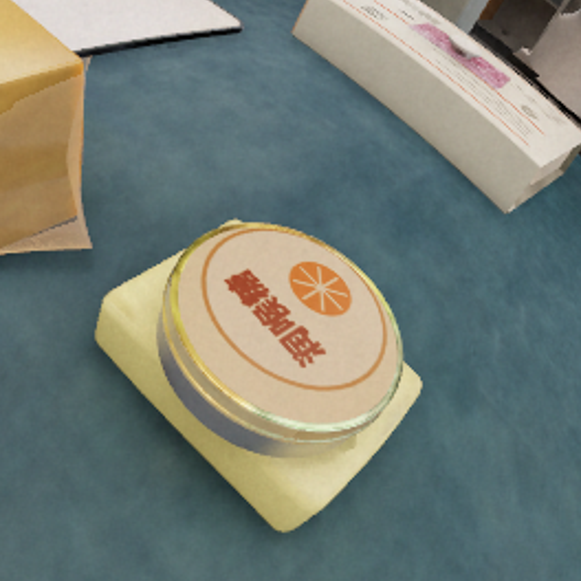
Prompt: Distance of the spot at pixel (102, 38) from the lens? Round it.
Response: Depth: 31 centimetres.

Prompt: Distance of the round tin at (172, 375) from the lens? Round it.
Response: Depth: 16 centimetres.

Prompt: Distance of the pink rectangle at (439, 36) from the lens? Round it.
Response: Depth: 44 centimetres.

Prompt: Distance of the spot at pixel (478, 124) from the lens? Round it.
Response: Depth: 37 centimetres.

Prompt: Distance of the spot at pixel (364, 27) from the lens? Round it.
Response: Depth: 39 centimetres.

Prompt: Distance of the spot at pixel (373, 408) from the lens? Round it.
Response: Depth: 16 centimetres.

